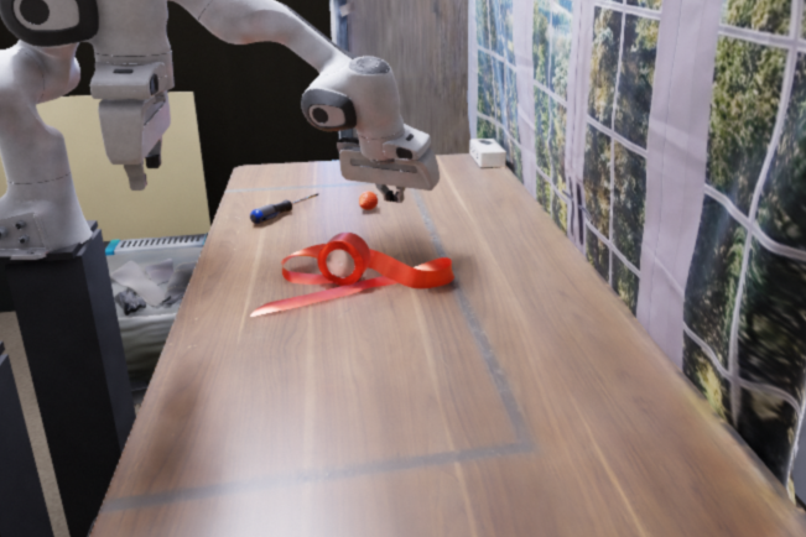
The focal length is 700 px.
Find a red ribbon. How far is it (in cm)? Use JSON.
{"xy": [351, 254], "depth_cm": 122.0}
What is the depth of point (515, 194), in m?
1.696
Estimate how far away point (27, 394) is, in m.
2.376
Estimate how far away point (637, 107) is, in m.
1.047
